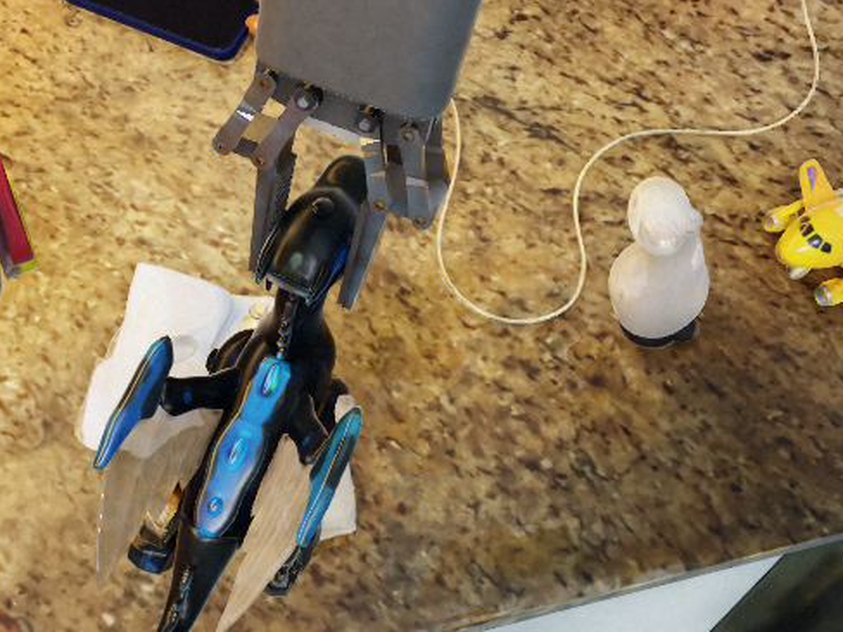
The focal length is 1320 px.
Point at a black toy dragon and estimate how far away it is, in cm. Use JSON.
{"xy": [194, 503], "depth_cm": 66.3}
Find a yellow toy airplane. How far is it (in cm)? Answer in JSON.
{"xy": [840, 237], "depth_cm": 86.3}
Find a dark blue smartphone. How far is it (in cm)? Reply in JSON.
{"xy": [218, 7], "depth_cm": 99.3}
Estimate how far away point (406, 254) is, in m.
0.91
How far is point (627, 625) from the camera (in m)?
1.03
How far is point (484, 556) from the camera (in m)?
0.80
